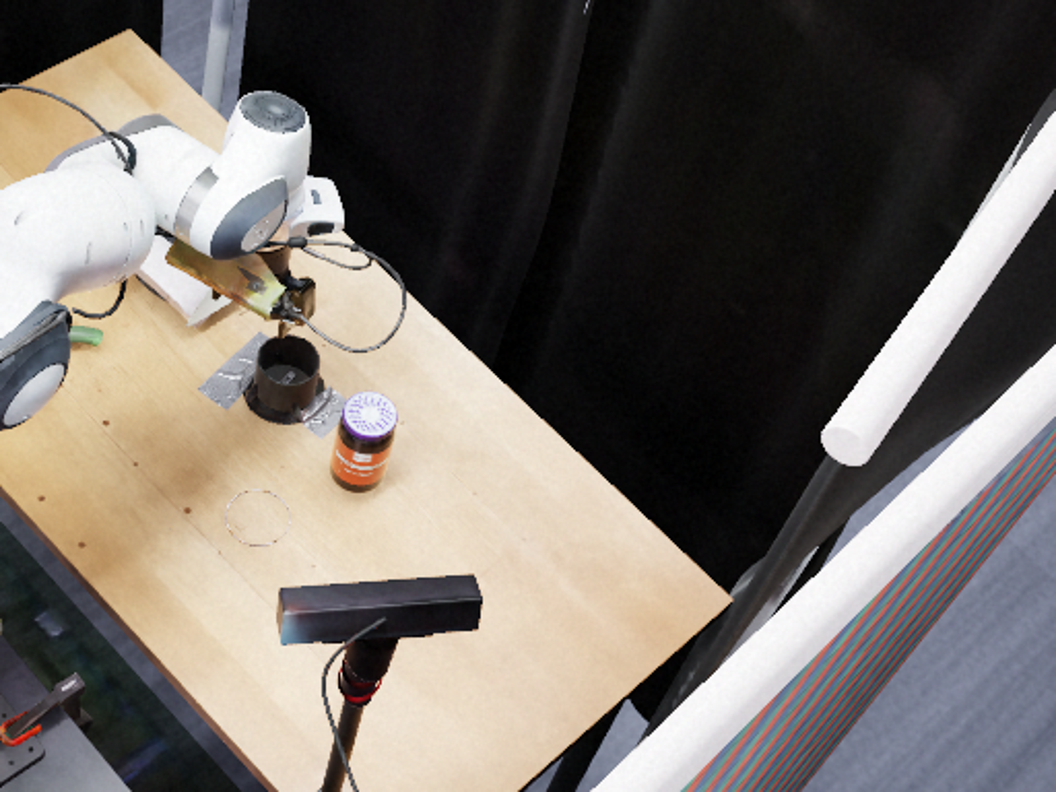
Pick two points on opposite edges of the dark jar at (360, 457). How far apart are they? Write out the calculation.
True span: about 6.9 cm
Edge pixels: (332, 451), (387, 464)
Span in the image = sqrt((387 - 332)^2 + (464 - 451)^2) = 57 px
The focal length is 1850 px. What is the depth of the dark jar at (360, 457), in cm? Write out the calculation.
Distance = focal length * true span / span in the image = 1850 * 6.9 / 57 = 223.9 cm
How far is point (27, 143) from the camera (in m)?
2.514
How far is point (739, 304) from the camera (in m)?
2.420
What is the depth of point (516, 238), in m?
2.642
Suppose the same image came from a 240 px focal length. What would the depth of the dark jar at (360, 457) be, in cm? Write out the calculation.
Distance = focal length * true span / span in the image = 240 * 6.9 / 57 = 29.1 cm
